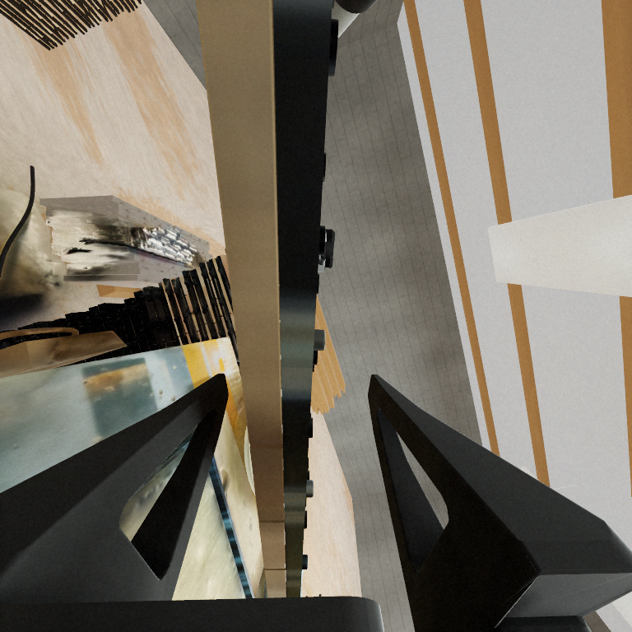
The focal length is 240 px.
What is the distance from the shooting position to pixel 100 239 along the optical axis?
2.788 feet

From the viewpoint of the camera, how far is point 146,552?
0.072 meters

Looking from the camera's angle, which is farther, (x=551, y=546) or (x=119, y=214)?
(x=119, y=214)

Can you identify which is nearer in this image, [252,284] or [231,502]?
[252,284]

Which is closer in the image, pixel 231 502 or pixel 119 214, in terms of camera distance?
pixel 231 502

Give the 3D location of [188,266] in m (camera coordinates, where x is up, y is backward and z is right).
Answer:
(0.245, -1.172, -0.630)

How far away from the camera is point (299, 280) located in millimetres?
56

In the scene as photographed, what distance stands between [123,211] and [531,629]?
3.884 ft

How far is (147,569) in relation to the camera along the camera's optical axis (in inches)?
2.40

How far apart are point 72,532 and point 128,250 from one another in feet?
3.398

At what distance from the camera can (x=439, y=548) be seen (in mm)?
57

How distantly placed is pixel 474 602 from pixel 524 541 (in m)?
0.023

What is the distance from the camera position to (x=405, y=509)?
0.081 metres

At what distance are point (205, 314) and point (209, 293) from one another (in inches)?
2.15

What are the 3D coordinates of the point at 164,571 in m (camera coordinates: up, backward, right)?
(-0.074, -0.069, -0.044)

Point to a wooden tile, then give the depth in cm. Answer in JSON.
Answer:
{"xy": [212, 323], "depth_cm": 61.2}

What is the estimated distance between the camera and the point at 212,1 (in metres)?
0.036

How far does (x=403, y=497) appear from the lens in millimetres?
83
